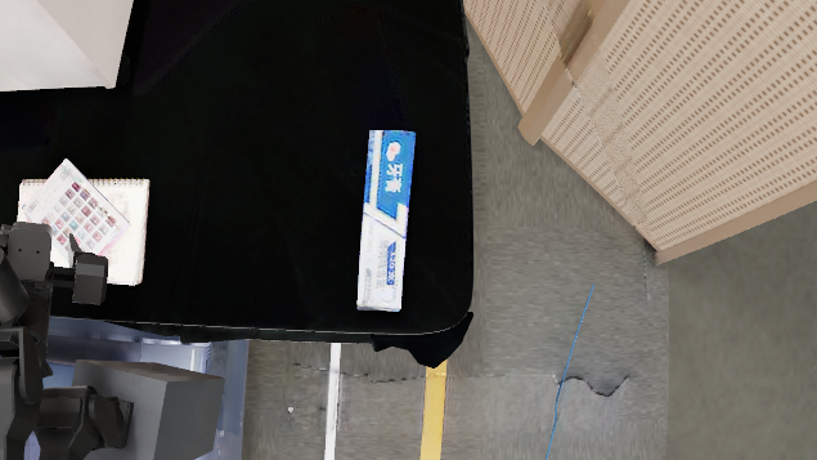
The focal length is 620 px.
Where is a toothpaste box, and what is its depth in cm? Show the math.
Location: (373, 251)
Edges: (377, 310), (392, 130)
Apparent size = √((392 − 377)² + (310 − 130)²) = 181 px
Real size ≈ 23.3 cm
Distance = focal length × real size / apparent size = 620 × 23.3 / 181 = 79.8 cm
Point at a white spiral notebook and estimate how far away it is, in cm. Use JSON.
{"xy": [121, 266], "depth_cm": 82.5}
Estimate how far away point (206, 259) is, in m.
0.825
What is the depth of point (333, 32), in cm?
87.9
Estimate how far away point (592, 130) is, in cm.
129.3
